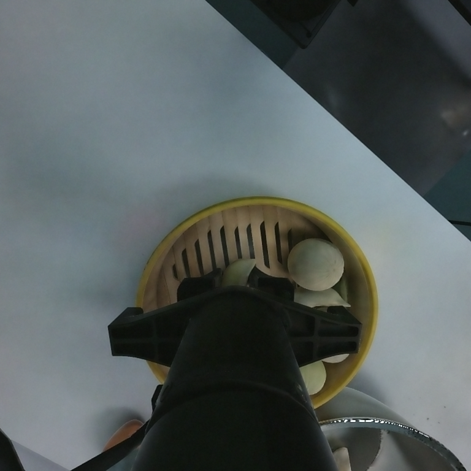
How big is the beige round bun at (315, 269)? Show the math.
Real size ~ 4.7 cm
Endpoints: (315, 238), (315, 290)
Apparent size = 290 - 238 = 52 px
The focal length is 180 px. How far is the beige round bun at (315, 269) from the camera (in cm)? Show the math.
Distance = focal length * real size / apparent size = 180 * 4.7 / 52 = 16.3 cm
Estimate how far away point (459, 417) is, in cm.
25.6
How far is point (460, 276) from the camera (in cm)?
22.2
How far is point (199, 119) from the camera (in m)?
0.192
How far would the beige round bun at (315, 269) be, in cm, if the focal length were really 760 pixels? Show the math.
Distance = focal length * real size / apparent size = 760 * 4.7 / 52 = 68.7 cm
